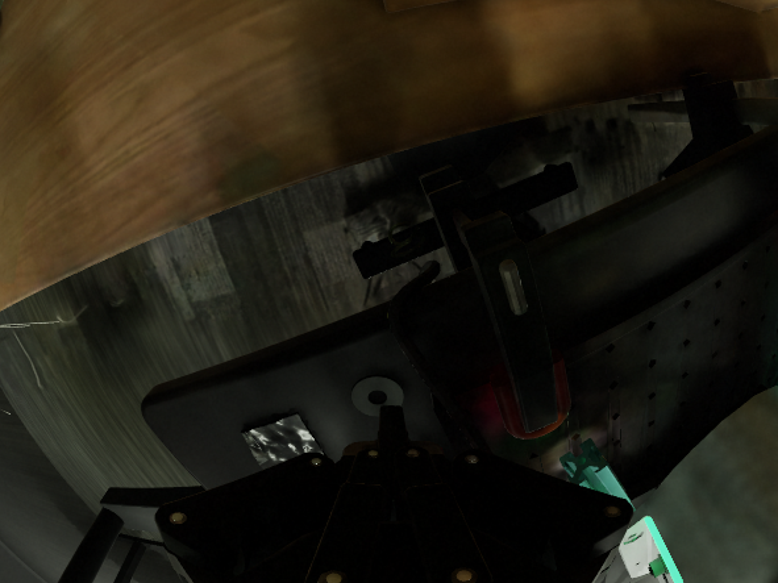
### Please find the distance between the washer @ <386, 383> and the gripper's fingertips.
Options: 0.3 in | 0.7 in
0.7 in

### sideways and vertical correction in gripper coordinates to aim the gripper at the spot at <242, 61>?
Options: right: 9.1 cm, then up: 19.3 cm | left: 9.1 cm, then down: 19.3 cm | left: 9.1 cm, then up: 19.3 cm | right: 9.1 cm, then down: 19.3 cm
left: 9.1 cm, then up: 19.3 cm

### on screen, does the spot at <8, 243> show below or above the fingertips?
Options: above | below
above

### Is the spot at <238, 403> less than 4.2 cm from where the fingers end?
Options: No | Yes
No

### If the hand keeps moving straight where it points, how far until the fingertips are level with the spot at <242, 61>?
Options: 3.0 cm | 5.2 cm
5.2 cm

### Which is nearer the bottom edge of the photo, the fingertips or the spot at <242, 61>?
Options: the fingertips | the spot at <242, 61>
the fingertips

